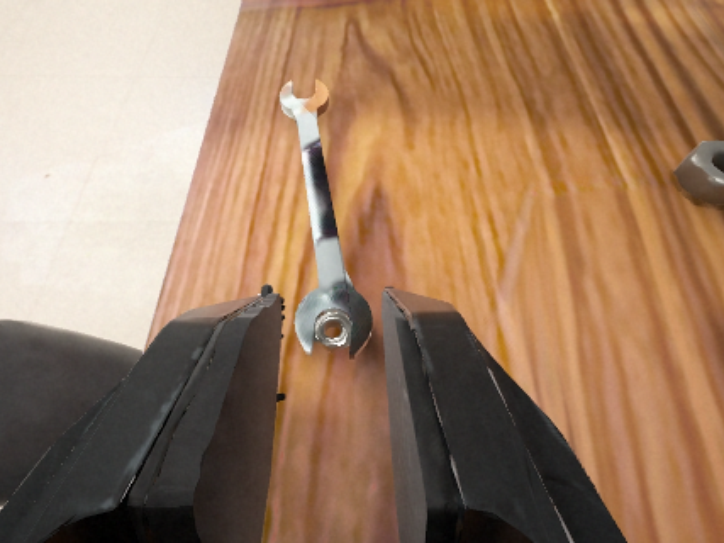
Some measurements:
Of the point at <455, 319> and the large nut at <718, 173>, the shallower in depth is the point at <455, 319>.
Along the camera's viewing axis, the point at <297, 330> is 0.092 meters out.
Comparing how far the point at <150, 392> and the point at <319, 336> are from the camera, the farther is the point at <319, 336>.
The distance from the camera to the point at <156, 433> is 0.032 meters.
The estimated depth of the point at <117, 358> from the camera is 0.235 meters.
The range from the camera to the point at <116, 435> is 0.031 meters.
